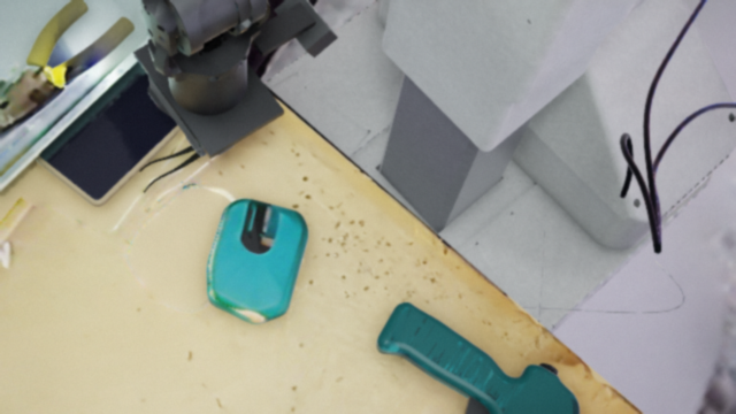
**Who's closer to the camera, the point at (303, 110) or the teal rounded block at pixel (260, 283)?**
The teal rounded block at pixel (260, 283)

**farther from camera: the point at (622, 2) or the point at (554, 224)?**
The point at (554, 224)

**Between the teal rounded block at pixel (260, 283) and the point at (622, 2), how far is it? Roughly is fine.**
0.4 m

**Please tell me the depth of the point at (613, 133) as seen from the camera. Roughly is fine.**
1.3 m

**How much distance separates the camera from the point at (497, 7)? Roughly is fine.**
0.9 m

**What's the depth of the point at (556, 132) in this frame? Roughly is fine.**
1.4 m

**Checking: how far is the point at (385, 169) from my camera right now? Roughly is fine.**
1.4 m

